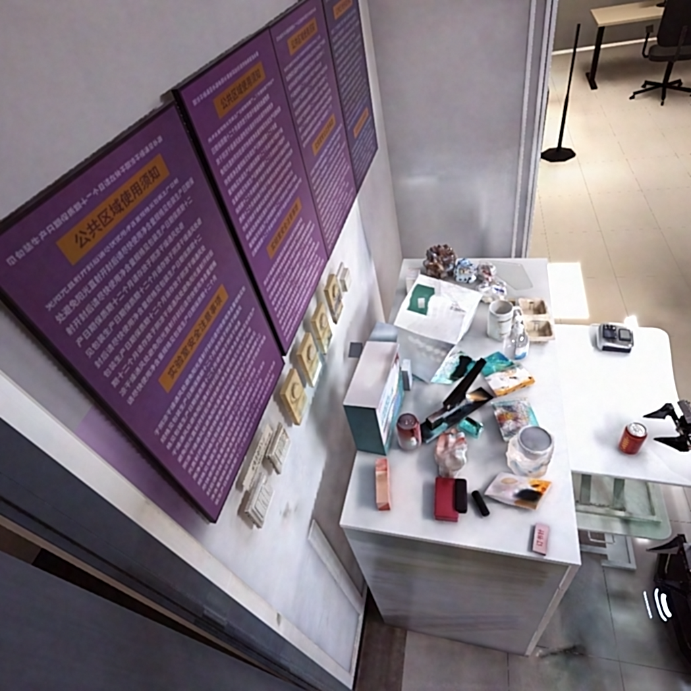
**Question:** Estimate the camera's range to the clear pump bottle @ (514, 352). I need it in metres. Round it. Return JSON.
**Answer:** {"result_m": 1.5}

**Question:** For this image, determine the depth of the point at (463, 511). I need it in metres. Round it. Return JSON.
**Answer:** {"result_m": 1.1}

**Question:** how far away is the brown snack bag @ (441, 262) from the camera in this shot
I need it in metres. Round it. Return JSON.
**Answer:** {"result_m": 1.8}

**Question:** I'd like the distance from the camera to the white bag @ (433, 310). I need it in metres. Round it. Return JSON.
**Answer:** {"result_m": 1.5}

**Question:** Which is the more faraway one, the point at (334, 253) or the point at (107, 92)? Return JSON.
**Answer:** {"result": "point at (334, 253)"}

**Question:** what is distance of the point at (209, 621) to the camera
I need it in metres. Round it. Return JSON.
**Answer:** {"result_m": 0.8}

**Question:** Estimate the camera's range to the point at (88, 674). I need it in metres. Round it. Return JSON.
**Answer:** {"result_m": 0.5}

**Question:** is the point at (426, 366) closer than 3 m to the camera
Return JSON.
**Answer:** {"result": true}

